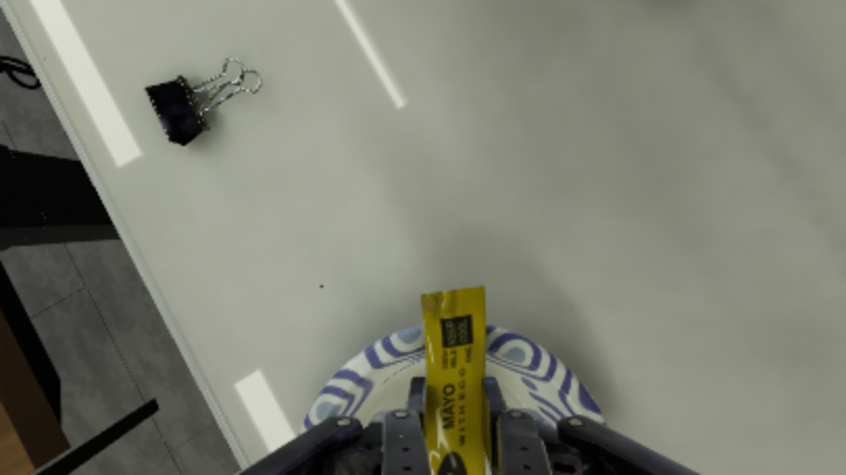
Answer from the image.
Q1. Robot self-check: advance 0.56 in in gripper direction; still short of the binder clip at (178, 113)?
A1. Yes

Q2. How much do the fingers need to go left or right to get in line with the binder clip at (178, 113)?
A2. 146 mm to the left

